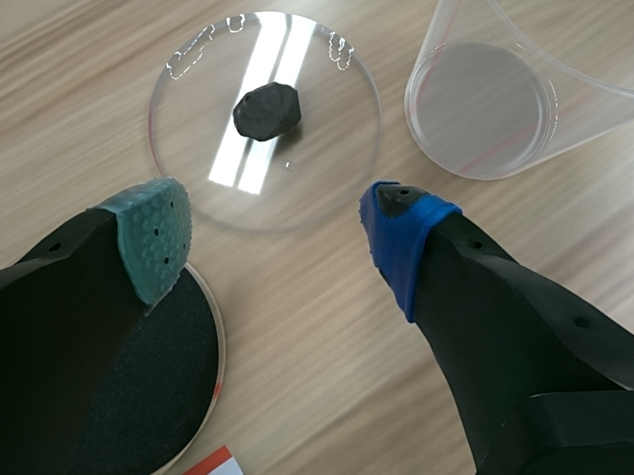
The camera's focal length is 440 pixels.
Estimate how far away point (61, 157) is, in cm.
17.6
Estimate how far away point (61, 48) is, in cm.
18.6
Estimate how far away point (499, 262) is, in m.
0.075
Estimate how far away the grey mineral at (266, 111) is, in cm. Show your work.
Physical size ≈ 2.7 cm
Edge pixels: (233, 124), (299, 100)
Apparent size = √((299 − 233)² + (124 − 100)²) = 70 px
Distance = focal length × physical size / apparent size = 440 × 2.7 / 70 = 17.0 cm
